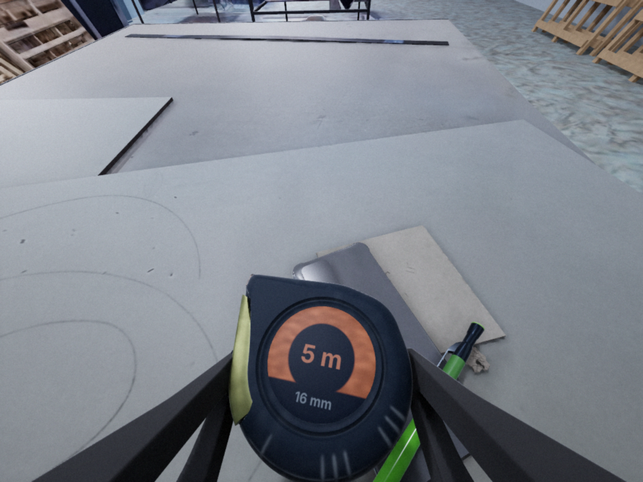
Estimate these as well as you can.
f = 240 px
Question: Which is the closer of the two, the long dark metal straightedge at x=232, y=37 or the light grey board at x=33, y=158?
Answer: the light grey board

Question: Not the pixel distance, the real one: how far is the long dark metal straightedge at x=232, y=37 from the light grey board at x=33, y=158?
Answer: roughly 0.688 m

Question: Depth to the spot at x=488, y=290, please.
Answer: roughly 0.213 m

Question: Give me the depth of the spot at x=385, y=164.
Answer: roughly 0.334 m

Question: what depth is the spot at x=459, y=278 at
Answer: roughly 0.216 m

